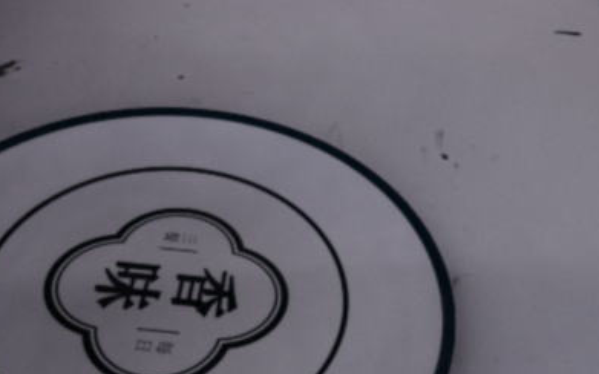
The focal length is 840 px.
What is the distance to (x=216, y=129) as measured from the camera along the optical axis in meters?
0.329

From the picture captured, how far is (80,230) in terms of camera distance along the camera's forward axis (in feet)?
0.968

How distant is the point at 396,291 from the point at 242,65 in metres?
0.158

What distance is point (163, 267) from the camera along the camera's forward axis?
11.24 inches

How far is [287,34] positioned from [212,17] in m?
0.039

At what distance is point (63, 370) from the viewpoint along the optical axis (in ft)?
0.825

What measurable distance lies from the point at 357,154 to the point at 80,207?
115 mm

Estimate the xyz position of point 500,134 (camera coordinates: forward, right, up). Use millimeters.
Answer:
(373, 90, 24)

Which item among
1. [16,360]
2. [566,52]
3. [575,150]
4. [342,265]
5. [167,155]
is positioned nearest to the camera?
[16,360]

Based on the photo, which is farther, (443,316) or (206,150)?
(206,150)

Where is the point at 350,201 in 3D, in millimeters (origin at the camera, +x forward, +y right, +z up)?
(309, 19, -5)

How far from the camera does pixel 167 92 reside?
37.2 centimetres

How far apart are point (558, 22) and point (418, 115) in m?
0.137

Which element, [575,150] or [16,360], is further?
[575,150]

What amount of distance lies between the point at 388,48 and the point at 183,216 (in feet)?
0.540

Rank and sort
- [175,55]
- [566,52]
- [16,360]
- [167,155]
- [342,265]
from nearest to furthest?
[16,360] → [342,265] → [167,155] → [175,55] → [566,52]

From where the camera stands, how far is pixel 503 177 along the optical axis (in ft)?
1.147

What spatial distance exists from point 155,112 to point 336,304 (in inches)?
4.22

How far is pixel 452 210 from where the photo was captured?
0.330 metres

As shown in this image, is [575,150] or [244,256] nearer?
[244,256]

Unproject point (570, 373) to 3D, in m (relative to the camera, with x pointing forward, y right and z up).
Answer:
(0.274, 0.089, -0.061)

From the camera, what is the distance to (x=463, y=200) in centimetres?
33.6

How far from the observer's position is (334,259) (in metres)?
0.294
